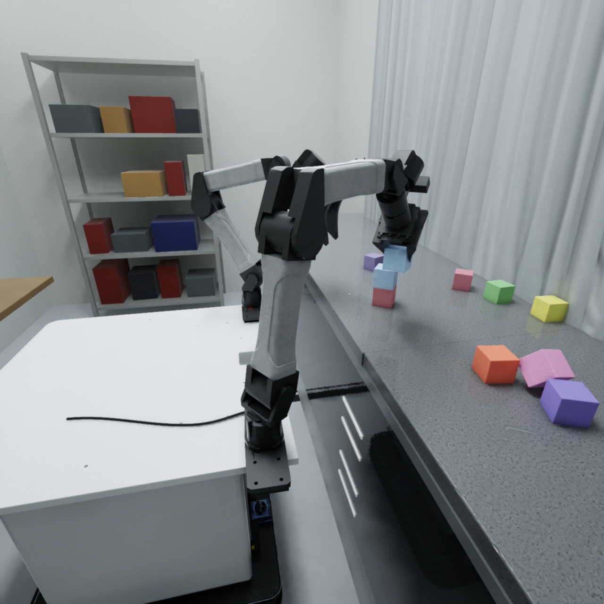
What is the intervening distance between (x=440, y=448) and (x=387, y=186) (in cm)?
44.9

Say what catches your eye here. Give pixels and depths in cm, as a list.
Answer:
- green block (498, 294): 98.3 cm
- orange block (496, 361): 63.7 cm
- yellow block (542, 311): 89.2 cm
- red block (383, 297): 96.3 cm
- pink block (531, 367): 62.5 cm

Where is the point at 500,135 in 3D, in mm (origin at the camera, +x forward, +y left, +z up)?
(1069, -617, 517)

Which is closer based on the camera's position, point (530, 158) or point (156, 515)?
point (156, 515)

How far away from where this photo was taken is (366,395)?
804mm

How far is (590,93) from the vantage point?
78.8cm

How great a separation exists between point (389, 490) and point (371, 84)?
7.443 ft

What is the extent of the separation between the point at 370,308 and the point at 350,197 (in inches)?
17.97

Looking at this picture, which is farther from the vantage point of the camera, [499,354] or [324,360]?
[324,360]

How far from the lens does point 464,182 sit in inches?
49.51

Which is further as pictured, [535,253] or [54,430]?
[535,253]

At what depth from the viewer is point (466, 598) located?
0.47 meters

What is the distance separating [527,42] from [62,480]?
1487mm

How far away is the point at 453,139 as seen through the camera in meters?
1.30

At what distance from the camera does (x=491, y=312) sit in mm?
944

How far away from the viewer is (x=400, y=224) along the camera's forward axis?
745mm

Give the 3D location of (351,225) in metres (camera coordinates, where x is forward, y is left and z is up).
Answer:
(2.001, -0.287, 0.443)

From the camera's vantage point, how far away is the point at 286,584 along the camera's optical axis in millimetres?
1102
